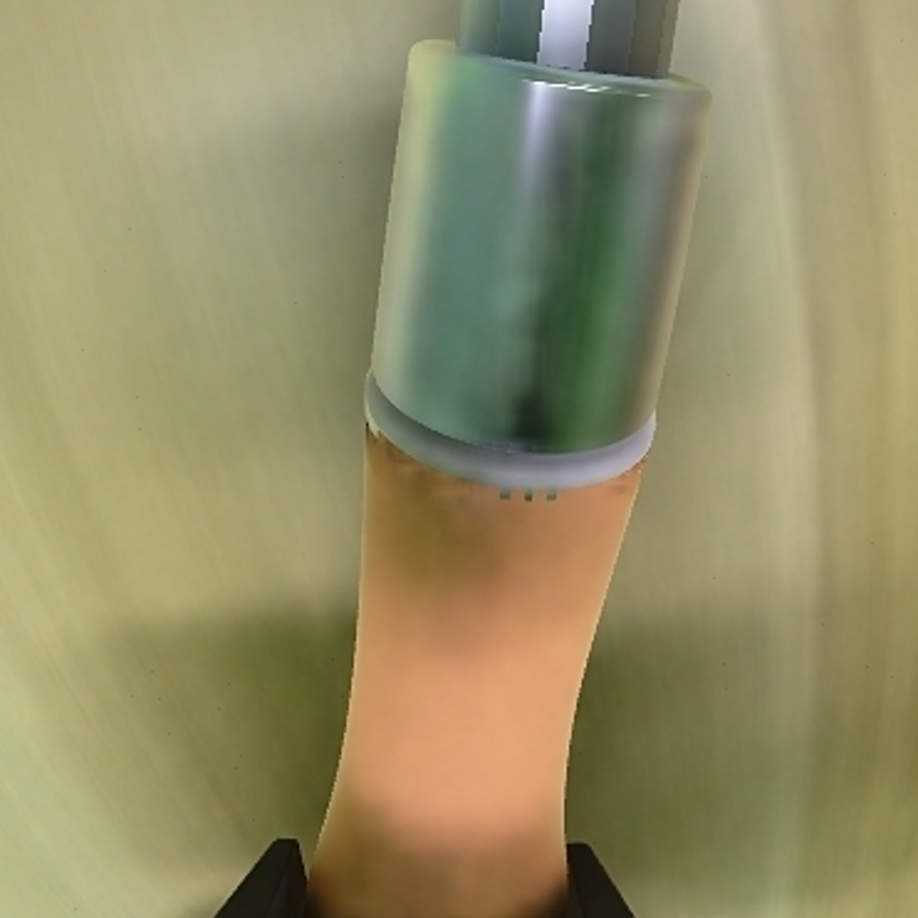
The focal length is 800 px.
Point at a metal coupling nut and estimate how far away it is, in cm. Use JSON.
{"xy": [486, 243], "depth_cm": 4.8}
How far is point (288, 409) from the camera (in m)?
0.110
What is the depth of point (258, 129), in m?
0.094
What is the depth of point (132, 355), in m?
0.107
